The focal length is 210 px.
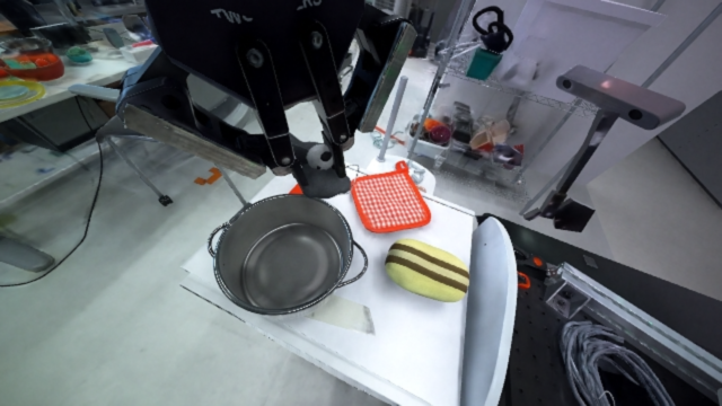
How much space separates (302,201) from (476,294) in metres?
0.232

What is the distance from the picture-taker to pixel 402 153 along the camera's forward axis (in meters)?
1.752

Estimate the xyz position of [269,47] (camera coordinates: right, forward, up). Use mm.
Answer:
(-38, 86, 64)

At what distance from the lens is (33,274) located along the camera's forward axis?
88.7cm

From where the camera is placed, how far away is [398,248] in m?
0.218

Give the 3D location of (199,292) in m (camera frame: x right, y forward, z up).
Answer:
(-0.161, 0.209, -0.089)

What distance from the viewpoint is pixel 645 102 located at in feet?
1.023

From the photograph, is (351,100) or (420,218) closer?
(351,100)

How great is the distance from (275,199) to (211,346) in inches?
37.56

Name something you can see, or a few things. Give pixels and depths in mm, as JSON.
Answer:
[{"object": "yellow plush", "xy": [450, 281], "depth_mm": 202}, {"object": "red checked cloth", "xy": [381, 192], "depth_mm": 323}, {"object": "steel pot", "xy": [291, 253], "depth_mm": 247}, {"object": "grey cable coil", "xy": [605, 395], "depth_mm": 275}]

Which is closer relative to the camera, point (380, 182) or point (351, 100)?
point (351, 100)

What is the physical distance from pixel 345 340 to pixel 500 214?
1609 mm

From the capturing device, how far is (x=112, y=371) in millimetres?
742

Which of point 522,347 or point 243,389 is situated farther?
point 243,389

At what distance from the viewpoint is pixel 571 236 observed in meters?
1.452

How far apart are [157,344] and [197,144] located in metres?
1.147

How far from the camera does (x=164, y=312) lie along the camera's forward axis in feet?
2.842

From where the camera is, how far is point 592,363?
11.93 inches
